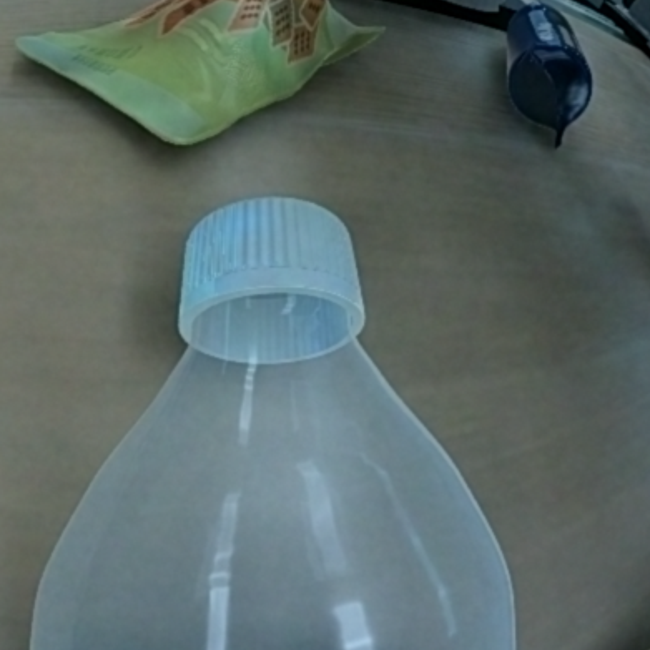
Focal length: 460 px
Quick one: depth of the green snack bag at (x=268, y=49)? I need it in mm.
128 mm.
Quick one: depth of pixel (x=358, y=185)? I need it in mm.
142 mm.
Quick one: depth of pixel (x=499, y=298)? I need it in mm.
141 mm.
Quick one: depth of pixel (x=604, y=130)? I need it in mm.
239 mm.
